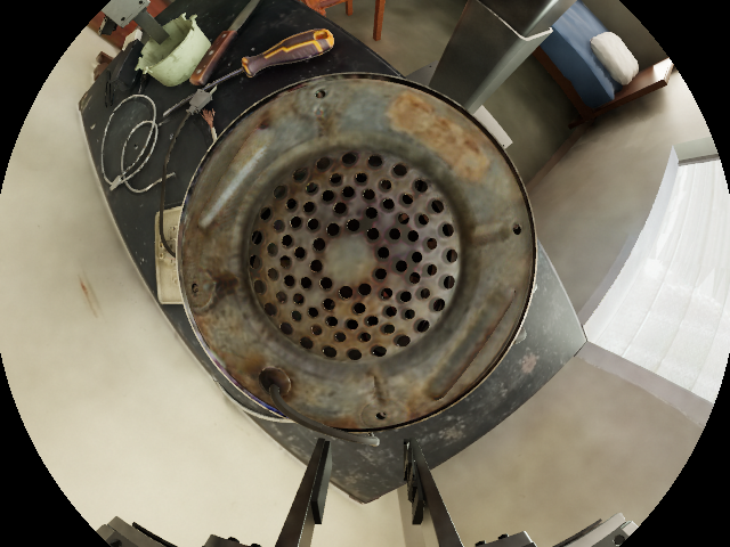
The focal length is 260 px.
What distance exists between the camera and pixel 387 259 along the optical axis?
0.102 m

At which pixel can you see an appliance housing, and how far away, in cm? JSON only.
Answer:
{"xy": [290, 89], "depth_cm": 10.0}

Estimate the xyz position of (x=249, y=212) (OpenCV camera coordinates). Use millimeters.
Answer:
(-54, -29, 110)

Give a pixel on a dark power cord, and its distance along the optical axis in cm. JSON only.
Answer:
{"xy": [274, 390], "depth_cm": 10.7}

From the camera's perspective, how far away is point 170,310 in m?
0.269

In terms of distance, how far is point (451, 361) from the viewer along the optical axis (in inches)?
4.39

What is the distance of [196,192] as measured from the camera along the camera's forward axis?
0.346ft

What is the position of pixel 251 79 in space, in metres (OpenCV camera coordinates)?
(-0.148, -0.253, 0.244)

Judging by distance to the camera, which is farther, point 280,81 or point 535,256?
point 280,81

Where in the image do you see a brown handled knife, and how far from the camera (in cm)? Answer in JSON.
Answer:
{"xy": [201, 72], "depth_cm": 22.4}

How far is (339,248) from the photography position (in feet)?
0.332

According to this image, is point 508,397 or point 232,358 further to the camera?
point 508,397

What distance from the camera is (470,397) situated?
284 mm

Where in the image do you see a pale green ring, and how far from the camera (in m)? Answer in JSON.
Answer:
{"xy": [178, 62], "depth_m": 0.195}

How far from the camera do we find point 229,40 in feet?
0.727

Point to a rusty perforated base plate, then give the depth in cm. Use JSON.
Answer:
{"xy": [469, 325], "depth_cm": 11.1}

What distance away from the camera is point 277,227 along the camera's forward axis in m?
0.201

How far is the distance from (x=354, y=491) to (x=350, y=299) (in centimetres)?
37.7

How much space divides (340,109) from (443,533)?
0.176m

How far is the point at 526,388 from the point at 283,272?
34.9cm

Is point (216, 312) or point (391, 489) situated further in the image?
point (391, 489)

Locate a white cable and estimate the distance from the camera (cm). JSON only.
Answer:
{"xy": [153, 122], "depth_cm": 23.4}

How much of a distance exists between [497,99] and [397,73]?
1.611 m
